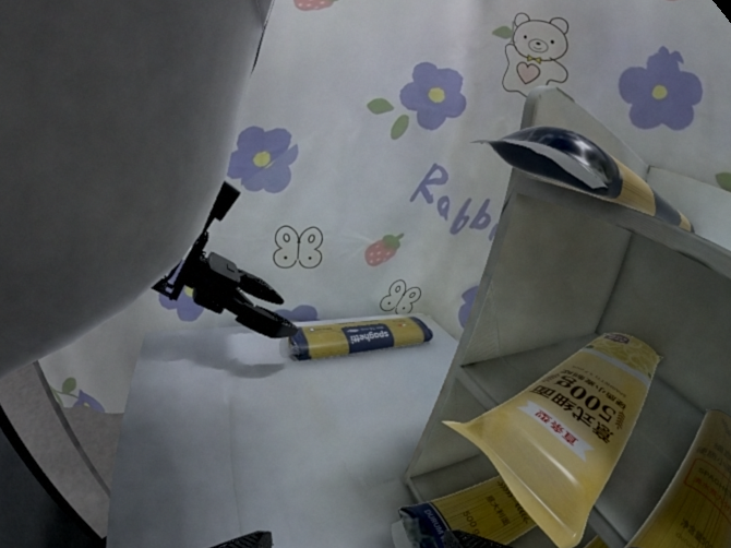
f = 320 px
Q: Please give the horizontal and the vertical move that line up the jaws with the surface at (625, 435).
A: Right 173 mm, up 20 mm
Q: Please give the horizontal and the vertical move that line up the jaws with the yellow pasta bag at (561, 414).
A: Right 123 mm, up 39 mm
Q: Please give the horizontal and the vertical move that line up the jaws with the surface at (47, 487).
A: Left 323 mm, down 88 mm
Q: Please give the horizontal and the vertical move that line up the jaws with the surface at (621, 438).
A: Right 165 mm, up 21 mm
